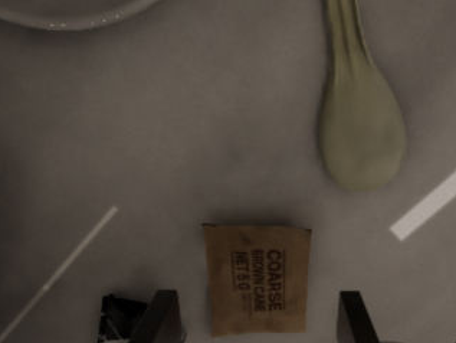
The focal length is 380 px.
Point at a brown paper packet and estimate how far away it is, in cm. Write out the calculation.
Pixel: (256, 288)
Opposite edges: (208, 280), (307, 274)
Size in the image = √((307 - 208)² + (280 - 274)²) = 99 px
Actual size ≈ 4.7 cm
Distance = focal length · actual size / size in the image = 380 · 4.7 / 99 = 18.0 cm
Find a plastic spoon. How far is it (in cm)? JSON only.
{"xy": [377, 149], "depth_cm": 14.9}
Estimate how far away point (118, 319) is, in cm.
17.4
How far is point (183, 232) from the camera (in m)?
0.17
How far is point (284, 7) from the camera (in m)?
0.14
